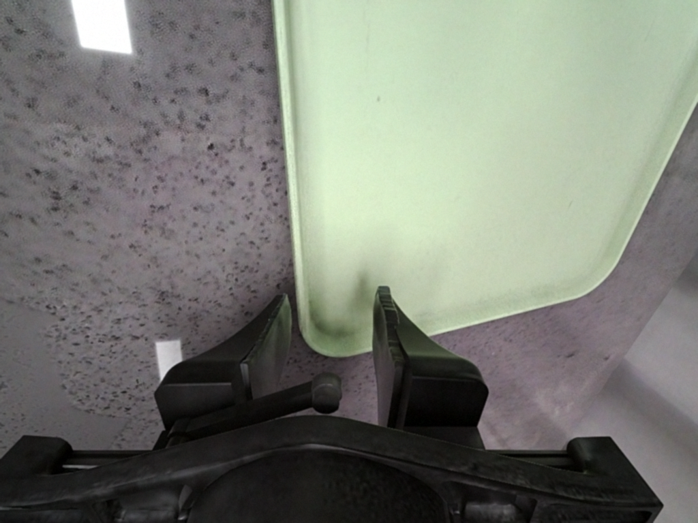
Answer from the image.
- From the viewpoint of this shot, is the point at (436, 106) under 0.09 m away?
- Nope
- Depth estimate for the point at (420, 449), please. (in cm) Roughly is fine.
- 7 cm
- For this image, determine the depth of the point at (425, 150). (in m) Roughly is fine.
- 0.18 m
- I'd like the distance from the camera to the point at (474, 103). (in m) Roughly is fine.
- 0.18 m
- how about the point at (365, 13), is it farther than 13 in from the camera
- Nope
